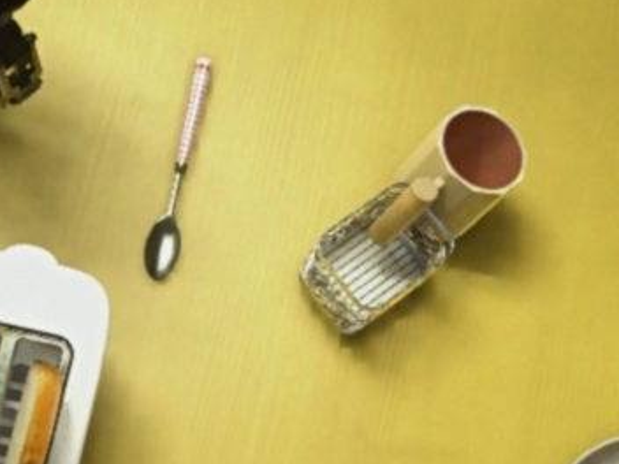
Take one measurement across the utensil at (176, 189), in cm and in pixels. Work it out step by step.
Real span ≈ 19.9 cm
Edges: (154, 279), (209, 60)
Span in pixels = sqrt((209 - 154)^2 + (279 - 60)^2) = 226 px
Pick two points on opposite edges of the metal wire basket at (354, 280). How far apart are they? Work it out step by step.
Real span ≈ 13.2 cm
Edges: (313, 302), (434, 212)
Span in pixels = sqrt((434 - 313)^2 + (302 - 212)^2) = 151 px
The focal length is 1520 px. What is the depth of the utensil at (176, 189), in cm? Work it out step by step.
Depth = focal length * real span / span in pixels = 1520 * 19.9 / 226 = 133.8 cm
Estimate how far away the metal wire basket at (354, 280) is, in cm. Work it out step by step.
Depth = focal length * real span / span in pixels = 1520 * 13.2 / 151 = 132.9 cm
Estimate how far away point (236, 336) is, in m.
1.276
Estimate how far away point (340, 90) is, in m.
1.362
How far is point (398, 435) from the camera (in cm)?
129.7
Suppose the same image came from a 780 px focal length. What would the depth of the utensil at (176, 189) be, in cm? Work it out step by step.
Depth = focal length * real span / span in pixels = 780 * 19.9 / 226 = 68.7 cm
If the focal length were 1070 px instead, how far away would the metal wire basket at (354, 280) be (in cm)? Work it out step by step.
Depth = focal length * real span / span in pixels = 1070 * 13.2 / 151 = 93.5 cm
